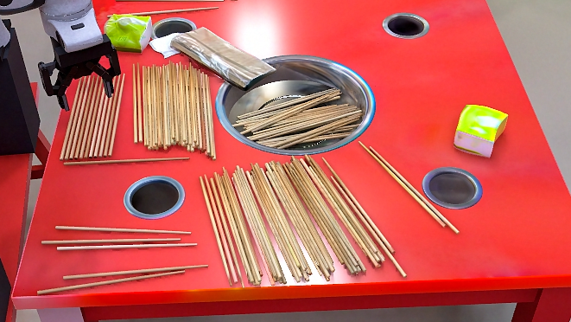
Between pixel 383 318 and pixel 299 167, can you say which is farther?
pixel 383 318

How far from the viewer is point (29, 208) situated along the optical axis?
2.608 meters

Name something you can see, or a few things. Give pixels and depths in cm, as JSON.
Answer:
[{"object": "chopstick", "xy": [269, 211], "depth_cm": 155.4}, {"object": "steel basin", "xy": [275, 91], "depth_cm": 196.3}]

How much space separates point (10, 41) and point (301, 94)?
761mm

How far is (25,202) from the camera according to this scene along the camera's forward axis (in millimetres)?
2062

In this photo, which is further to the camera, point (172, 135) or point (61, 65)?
point (172, 135)

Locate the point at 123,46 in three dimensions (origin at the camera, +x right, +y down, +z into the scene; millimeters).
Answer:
(-407, -287, 1976)

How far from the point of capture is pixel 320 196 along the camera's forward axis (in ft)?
5.257

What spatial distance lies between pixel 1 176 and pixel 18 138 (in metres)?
0.110

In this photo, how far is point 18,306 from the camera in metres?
1.440

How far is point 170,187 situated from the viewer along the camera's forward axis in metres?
1.639

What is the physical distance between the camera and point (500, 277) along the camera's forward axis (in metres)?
1.454

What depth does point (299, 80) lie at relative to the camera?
1996 millimetres

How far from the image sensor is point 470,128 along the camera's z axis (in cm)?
168.1

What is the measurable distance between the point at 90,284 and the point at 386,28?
41.44 inches

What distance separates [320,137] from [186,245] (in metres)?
0.470

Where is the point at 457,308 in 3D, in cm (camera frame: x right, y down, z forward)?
(50.7, 43.5, 230.2)
